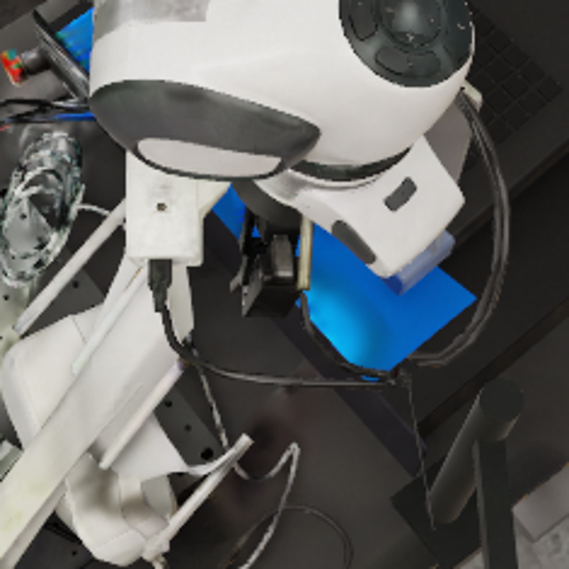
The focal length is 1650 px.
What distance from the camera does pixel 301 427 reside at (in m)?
1.322

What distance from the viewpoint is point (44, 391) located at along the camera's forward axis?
120.7cm

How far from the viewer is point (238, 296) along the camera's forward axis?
4.462 ft

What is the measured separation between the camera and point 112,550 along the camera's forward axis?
1185mm

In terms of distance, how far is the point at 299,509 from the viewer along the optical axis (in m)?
1.292

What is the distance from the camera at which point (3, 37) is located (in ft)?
4.719

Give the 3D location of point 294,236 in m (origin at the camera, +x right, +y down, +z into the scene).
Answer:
(0.006, -0.029, 0.971)

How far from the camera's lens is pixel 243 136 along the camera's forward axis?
0.768 meters

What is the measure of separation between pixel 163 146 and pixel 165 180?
105 mm

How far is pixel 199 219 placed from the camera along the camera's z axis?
88.7 cm

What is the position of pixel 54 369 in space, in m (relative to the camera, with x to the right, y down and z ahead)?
(-0.170, 0.062, 1.216)

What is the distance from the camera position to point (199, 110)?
0.757 metres

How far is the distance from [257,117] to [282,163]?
3.8 centimetres

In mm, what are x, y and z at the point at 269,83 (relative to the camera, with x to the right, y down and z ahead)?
(-7, -93, 755)

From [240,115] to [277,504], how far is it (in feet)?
1.947
